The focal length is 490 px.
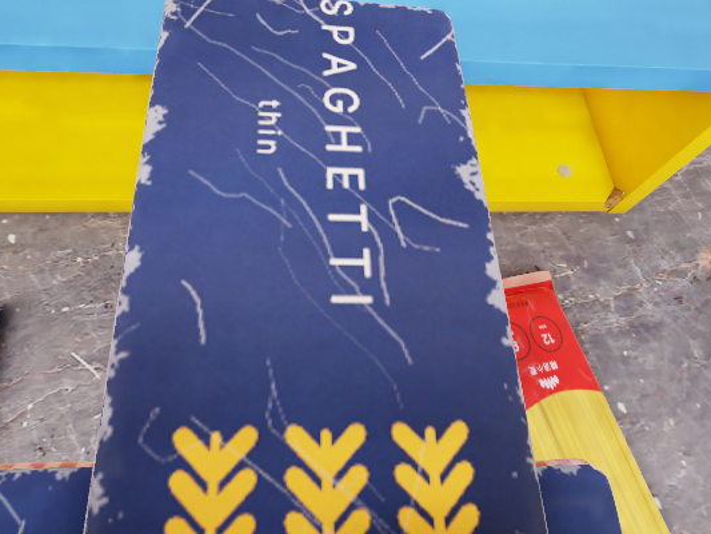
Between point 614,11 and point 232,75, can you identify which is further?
point 614,11

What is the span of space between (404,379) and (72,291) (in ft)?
0.977

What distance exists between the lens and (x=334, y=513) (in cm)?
7.1

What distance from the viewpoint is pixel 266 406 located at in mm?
75

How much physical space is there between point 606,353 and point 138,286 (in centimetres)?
34.1

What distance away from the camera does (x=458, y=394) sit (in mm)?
81

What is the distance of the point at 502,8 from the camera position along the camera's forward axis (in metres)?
0.257

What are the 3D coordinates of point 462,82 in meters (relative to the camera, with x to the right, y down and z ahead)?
(0.024, -0.041, 0.110)

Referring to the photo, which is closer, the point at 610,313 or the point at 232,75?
the point at 232,75

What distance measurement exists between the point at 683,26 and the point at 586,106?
147 millimetres

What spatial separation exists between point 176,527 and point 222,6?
0.338ft

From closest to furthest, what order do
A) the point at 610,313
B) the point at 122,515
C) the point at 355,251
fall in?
1. the point at 122,515
2. the point at 355,251
3. the point at 610,313

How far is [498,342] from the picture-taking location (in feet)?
0.281

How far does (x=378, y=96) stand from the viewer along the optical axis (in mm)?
104

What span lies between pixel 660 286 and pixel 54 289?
0.426 meters

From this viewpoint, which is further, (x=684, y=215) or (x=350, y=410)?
(x=684, y=215)

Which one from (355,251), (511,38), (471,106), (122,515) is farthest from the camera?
(471,106)

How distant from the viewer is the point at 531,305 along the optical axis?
32.4 cm

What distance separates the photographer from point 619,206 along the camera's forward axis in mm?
385

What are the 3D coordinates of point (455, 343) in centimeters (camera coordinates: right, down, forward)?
(1.7, 1.3, 8.4)

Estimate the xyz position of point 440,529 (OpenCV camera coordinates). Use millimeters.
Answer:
(12, 39, 73)

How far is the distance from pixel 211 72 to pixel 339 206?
0.040 meters

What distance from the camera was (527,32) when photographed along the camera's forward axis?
0.826 feet
